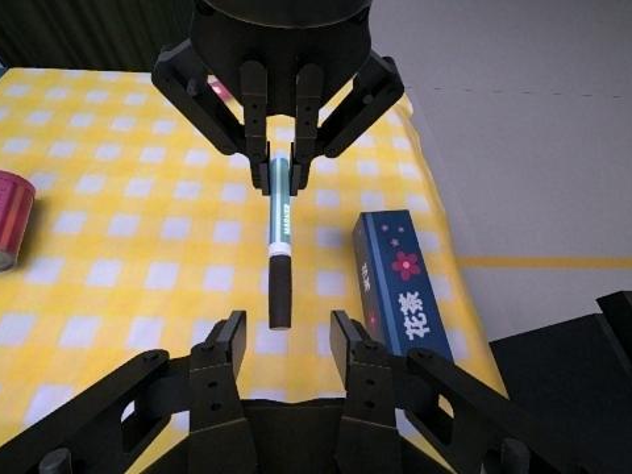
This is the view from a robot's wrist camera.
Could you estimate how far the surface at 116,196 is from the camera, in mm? 300 millimeters
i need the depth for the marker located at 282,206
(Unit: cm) 20.3 centimeters
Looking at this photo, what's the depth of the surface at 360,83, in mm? 150 millimeters
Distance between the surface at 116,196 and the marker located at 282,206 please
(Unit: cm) 22.7 centimeters
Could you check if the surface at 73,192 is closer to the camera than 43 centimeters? yes
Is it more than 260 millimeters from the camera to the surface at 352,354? no
